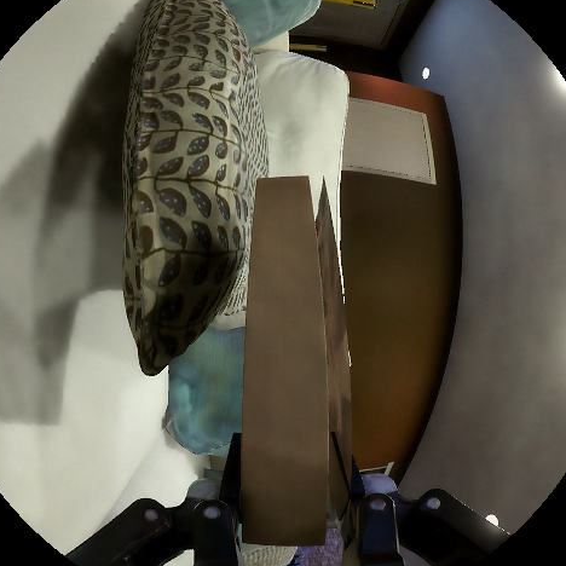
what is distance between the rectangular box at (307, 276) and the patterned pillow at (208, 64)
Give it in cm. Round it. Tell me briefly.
Approximately 20 centimeters.

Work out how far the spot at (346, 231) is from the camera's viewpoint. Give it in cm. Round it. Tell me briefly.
I'd estimate 191 centimeters.

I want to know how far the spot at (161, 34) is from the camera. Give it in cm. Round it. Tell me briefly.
Around 11 centimeters.

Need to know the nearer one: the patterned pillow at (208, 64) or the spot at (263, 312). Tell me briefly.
The spot at (263, 312) is closest.

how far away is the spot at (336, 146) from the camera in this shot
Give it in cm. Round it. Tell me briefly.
Approximately 61 centimeters.

